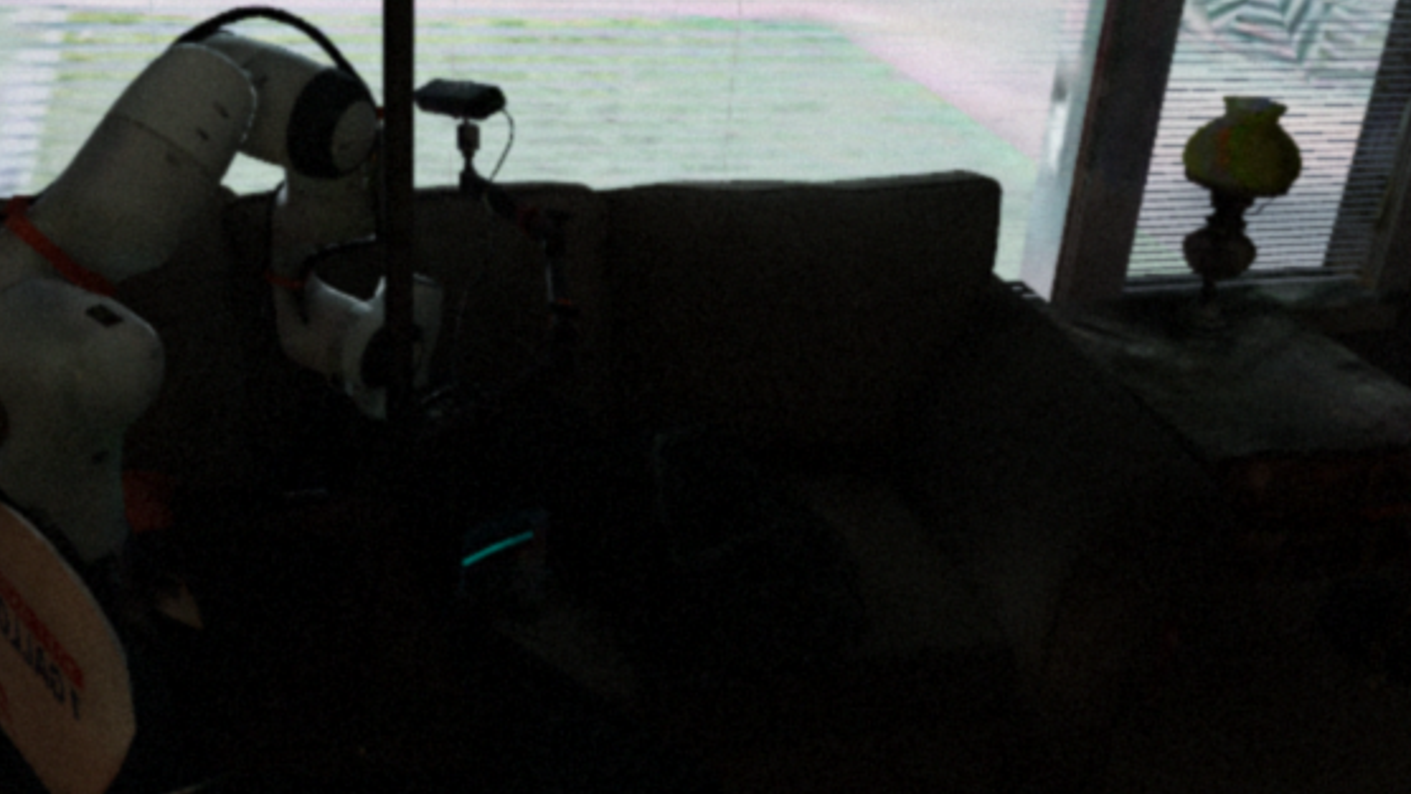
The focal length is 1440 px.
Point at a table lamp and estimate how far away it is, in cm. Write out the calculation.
Location: (1244, 143)
Endpoints: (1220, 347), (1250, 96)
Size in the image = sqrt((1250 - 1220)^2 + (347 - 96)^2) = 253 px
Real size ≈ 45.8 cm
Distance = focal length * real size / size in the image = 1440 * 45.8 / 253 = 260.7 cm
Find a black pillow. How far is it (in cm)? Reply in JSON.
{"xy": [661, 556], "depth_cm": 195.2}
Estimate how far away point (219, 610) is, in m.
0.945
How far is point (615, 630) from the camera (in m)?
2.017
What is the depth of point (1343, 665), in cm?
278.1
